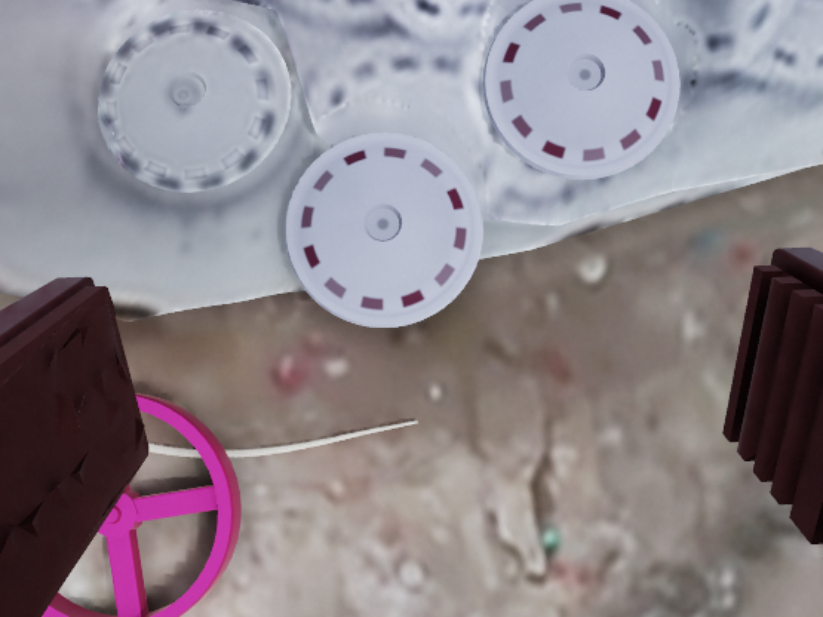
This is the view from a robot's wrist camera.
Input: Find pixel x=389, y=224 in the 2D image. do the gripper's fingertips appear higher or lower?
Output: Lower.
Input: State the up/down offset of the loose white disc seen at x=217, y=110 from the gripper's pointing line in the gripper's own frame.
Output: 1.7 centimeters up.
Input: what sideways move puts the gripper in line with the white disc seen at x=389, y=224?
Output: 0.9 centimeters to the left.
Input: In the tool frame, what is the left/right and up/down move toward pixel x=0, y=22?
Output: 10.7 centimeters to the left and 3.7 centimeters up.
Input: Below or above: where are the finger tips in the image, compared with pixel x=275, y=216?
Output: Below.
